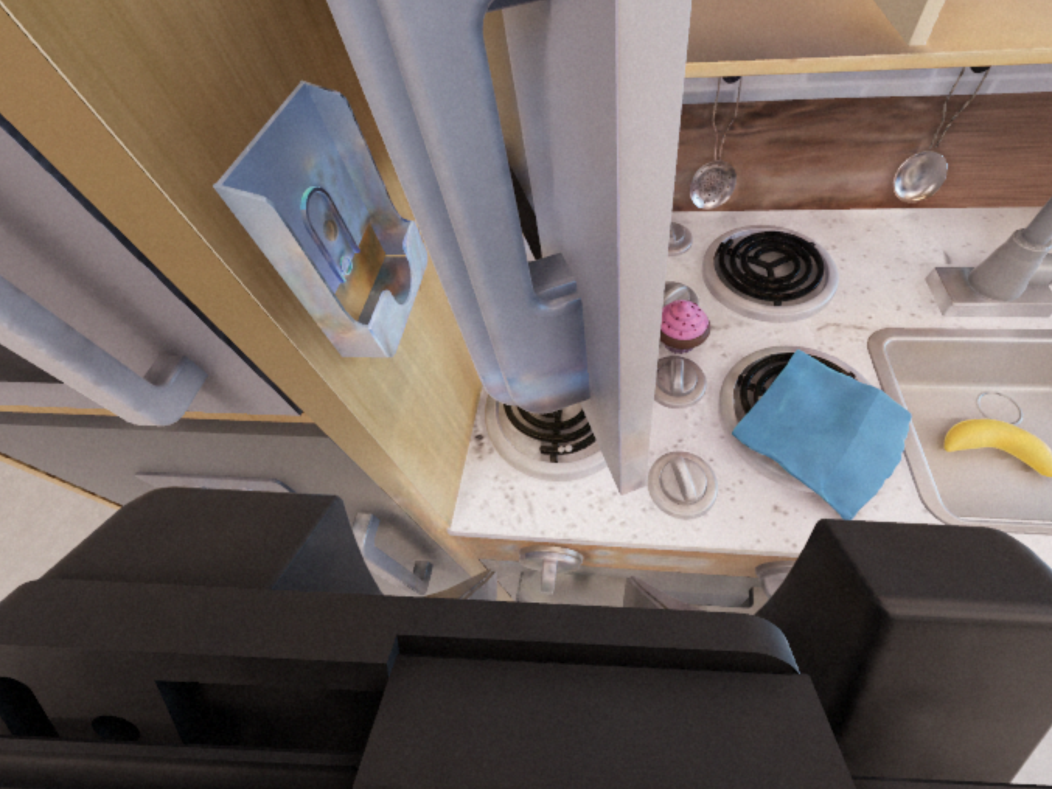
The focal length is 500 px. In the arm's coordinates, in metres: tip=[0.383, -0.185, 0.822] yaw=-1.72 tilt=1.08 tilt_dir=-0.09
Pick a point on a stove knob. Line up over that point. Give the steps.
Stove knob: at (676, 476)
Going straight down, the gripper lands at: (608, 697)
Offset right in the image ≈ 0.065 m
Offset up in the image ≈ 0.121 m
Image right, in the arm's axes = (cos(yaw), sin(yaw)) = (cos(-1.72), sin(-1.72)) = (-0.149, -0.989)
Image up, in the arm's axes = (-sin(yaw), cos(yaw)) = (0.989, -0.149)
Move = offset right * image right + offset up * image up = 0.065 * (-0.149, -0.989) + 0.121 * (0.989, -0.149) = (0.110, -0.082) m
Target = tip + move = (0.383, -0.185) + (0.110, -0.082) = (0.493, -0.267) m
Distance to move = sqrt(0.110^2 + (-0.082)^2) = 0.137 m
Already lined up (within 0.02 m)? 0.137 >= 0.02, so no
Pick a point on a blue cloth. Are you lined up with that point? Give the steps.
Blue cloth: at (858, 434)
Going straight down, the gripper lands at: (608, 697)
Offset right in the image ≈ 0.201 m
Offset up in the image ≈ 0.148 m
Image right, in the arm's axes = (cos(yaw), sin(yaw)) = (cos(-1.72), sin(-1.72)) = (-0.149, -0.989)
Image up, in the arm's axes = (-sin(yaw), cos(yaw)) = (0.989, -0.149)
Move = offset right * image right + offset up * image up = 0.201 * (-0.149, -0.989) + 0.148 * (0.989, -0.149) = (0.116, -0.221) m
Target = tip + move = (0.383, -0.185) + (0.116, -0.221) = (0.499, -0.406) m
Distance to move = sqrt(0.116^2 + (-0.221)^2) = 0.250 m
Lined up (within 0.02 m)? 0.250 >= 0.02, so no
